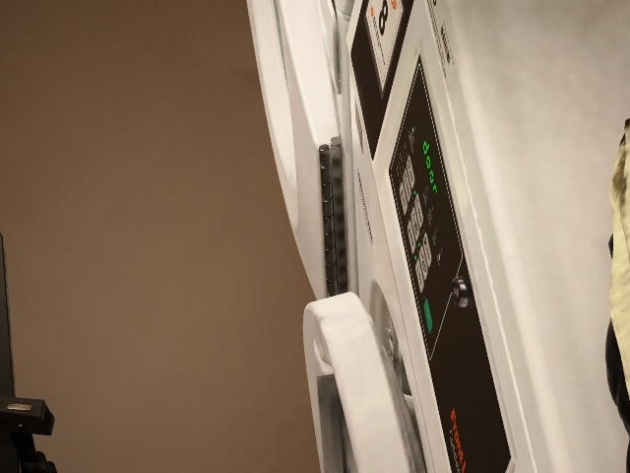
the spot at pixel column 445, row 404/the spot at pixel column 278, row 33 farther from lens	The spot at pixel column 278, row 33.
the spot at pixel column 303, row 378 camera distance	10 feet.
camera range to the spot at pixel column 233, row 306	10 feet.
the spot at pixel column 189, row 126 distance from viewpoint	11 feet.
distance from the spot at pixel column 137, row 152 to the spot at pixel column 243, row 353	1 foot.
measured depth of the spot at pixel column 137, row 152	11 feet.
